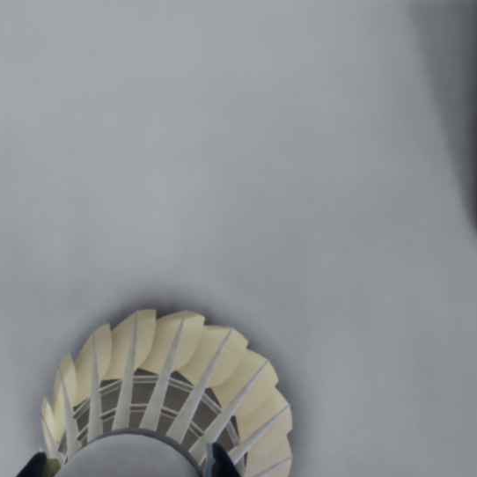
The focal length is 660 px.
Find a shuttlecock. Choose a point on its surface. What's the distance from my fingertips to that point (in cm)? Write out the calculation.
Where the fingertips would meet: at (130, 475), depth ≈ 10.7 cm
Shuttlecock: at (262, 428), depth ≈ 14.7 cm
Forward = object depth - fingertip depth = 14.7 - 10.7 = 4.0 cm
Right of the fingertips ≈ 2.6 cm
Down from the fingertips ≈ 0.3 cm
Total distance = √(forward² + right² + down²) = √(4.0² + 2.6² + 0.3²) = 4.8 cm
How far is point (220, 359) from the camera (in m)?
0.15
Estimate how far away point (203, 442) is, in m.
0.12
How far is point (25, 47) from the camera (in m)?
0.20
